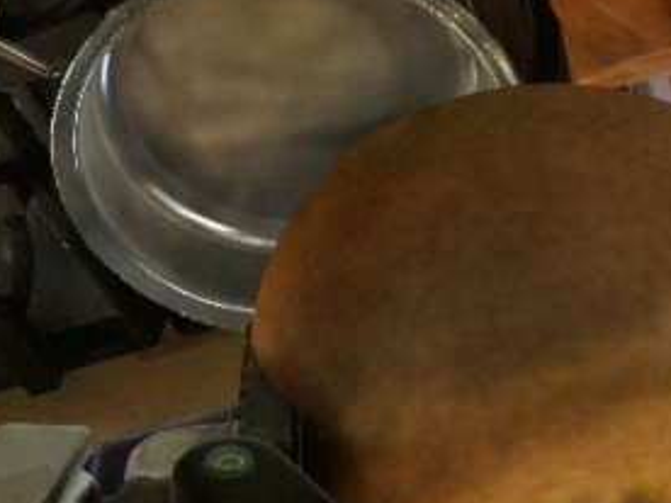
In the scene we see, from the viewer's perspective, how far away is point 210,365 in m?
0.389

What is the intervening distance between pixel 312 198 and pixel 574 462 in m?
0.049

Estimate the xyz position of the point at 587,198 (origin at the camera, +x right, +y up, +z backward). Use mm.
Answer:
(26, 6, -127)

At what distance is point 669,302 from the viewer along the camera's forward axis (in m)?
0.121

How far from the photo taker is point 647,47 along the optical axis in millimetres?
223

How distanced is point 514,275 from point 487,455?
0.75 inches

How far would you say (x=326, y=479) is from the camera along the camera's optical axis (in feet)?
0.435

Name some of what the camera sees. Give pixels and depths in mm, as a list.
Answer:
- steel pan (217, 74): 271 mm

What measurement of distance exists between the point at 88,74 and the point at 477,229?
131 millimetres

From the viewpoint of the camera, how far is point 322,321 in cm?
13.4

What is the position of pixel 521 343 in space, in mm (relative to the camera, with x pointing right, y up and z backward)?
(19, -9, -121)

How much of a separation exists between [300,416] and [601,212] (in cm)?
4.0

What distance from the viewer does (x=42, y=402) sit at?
1.313 ft

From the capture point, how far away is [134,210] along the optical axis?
0.281 meters

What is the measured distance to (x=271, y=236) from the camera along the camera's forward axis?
30.1 centimetres
